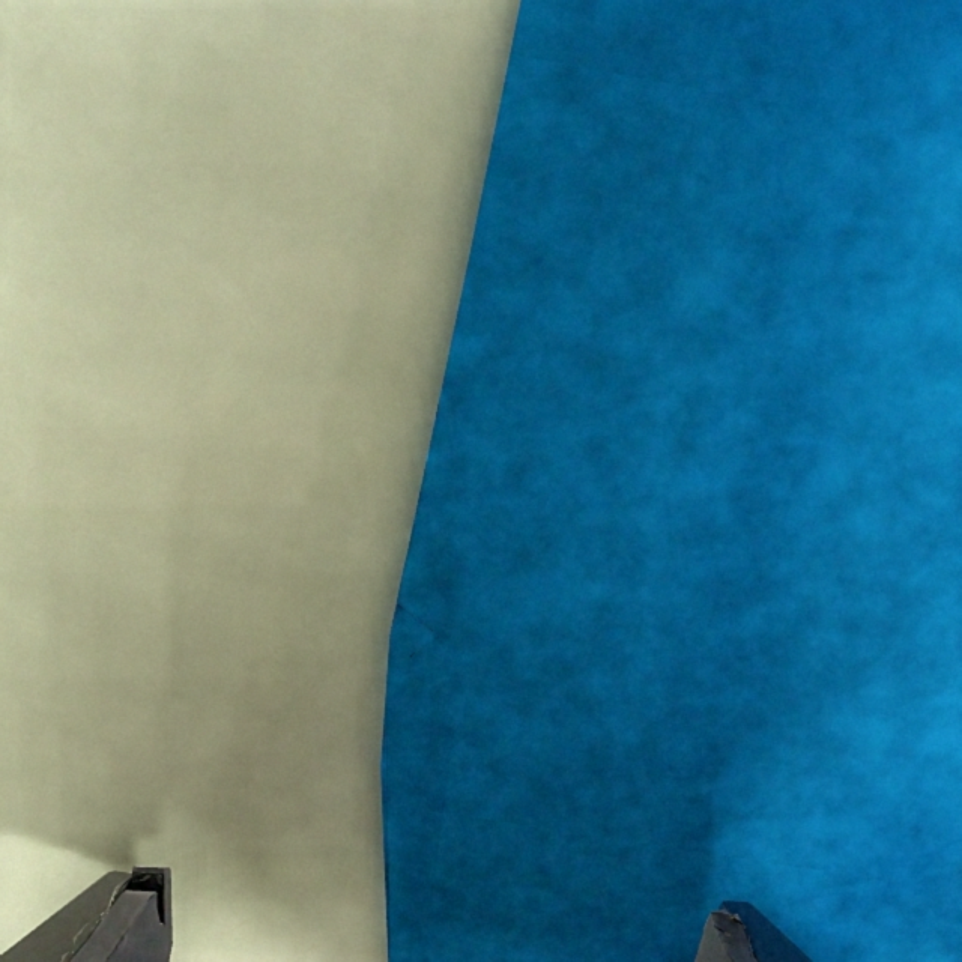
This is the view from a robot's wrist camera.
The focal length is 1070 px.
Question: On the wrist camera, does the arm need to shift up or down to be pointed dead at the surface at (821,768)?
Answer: up

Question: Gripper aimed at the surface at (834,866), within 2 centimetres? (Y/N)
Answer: N

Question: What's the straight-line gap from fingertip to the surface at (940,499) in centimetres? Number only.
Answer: 5.7

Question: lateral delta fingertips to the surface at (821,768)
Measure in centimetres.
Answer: 3.4 right

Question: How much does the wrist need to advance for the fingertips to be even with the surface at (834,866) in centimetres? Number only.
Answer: 0.8

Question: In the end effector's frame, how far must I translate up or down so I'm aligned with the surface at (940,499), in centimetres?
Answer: 3.9 up

